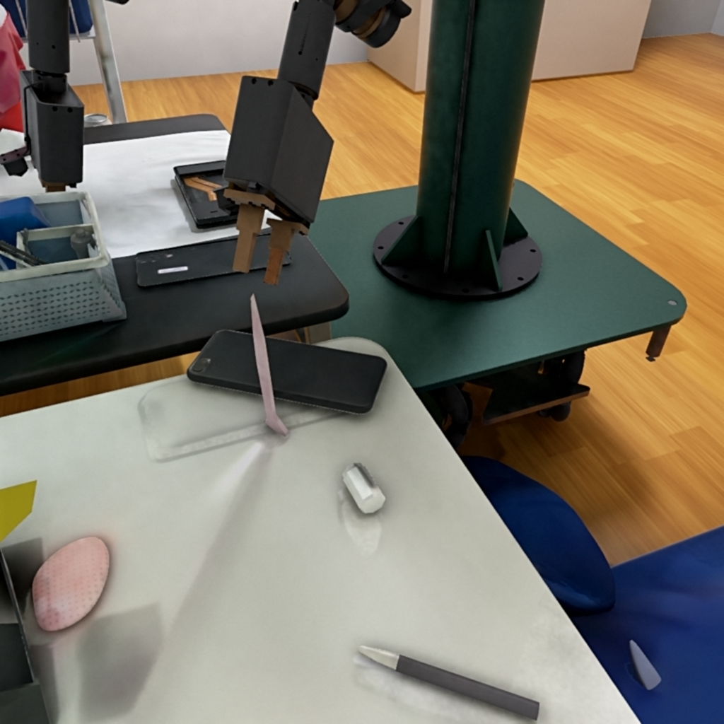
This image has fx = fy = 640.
Estimate the distance from the camera to the black phone back cover at [157, 274]. Answer in a sentence.
The camera sees the black phone back cover at [157, 274] at a depth of 73.2 centimeters.
Estimate the distance from the camera to the pale pink strip at [260, 345]. Answer in a sentence.
The camera sees the pale pink strip at [260, 345] at a depth of 47.7 centimeters.
Estimate the distance from the camera to the small faceted cylinder at [369, 491]. Answer in a sentence.
The camera sees the small faceted cylinder at [369, 491] at a depth of 45.8 centimeters.
Estimate the distance from the camera to the craft knife at [407, 665]. Answer in a sentence.
The camera sees the craft knife at [407, 665] at a depth of 37.5 centimeters.
Estimate the distance from the camera to the surface at [647, 590]. Answer in a sentence.
The camera sees the surface at [647, 590] at a depth of 72.4 centimeters.
